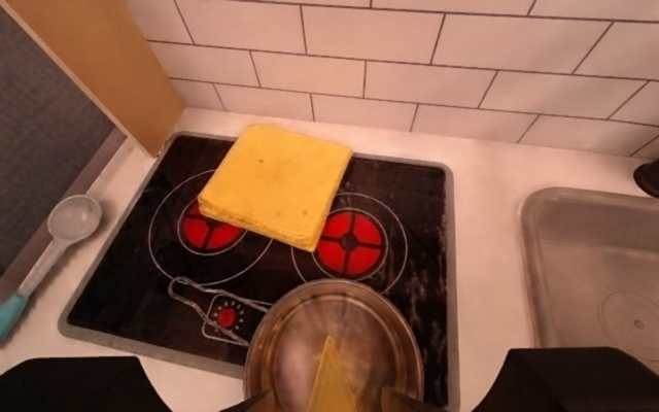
<question>Please find the distance between the spoon at column 83, row 210 and the gripper's fingertips.</question>
<answer>25.0 centimetres</answer>
<question>which direction should the robot hand go, and how much, to face the yellow folded cloth at column 259, row 187 straight on</question>
<answer>Left 5.7 centimetres / up 7.6 centimetres</answer>
<question>Are my finger tips less than 10 centimetres off from the point at column 114, row 280? (Y/N)</question>
<answer>N</answer>
<question>How far ahead of the fingertips is the yellow folded cloth at column 259, row 187, measured along the gripper's pointing direction?</question>
<answer>12.8 centimetres</answer>
<question>Is the gap between the fingertips and the point at column 466, row 297 smaller than 7 centimetres? (Y/N)</question>
<answer>N</answer>
<question>Which direction and how far sideways to align the fingertips with the point at column 389, row 119?</question>
<answer>Right 6.2 centimetres</answer>
<question>distance camera the point at column 389, row 119</question>
<answer>27.0 centimetres</answer>
